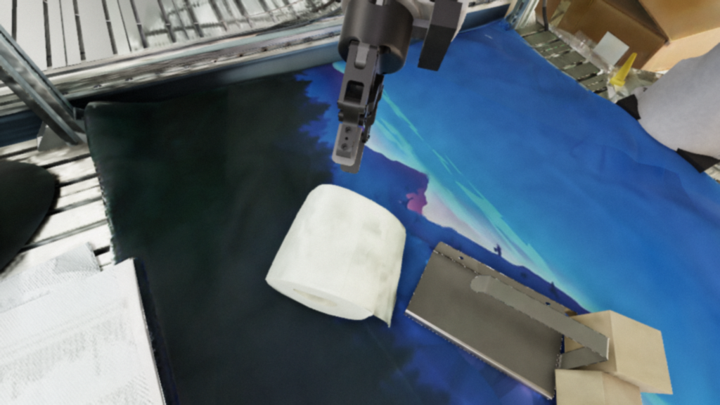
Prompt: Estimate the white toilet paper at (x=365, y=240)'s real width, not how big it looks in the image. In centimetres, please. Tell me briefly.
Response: I'd say 13.0 centimeters.

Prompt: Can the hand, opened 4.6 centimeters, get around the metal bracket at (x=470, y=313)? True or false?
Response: False.

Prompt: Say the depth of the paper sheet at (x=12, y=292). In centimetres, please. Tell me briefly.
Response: Estimated at 33.9 centimeters.

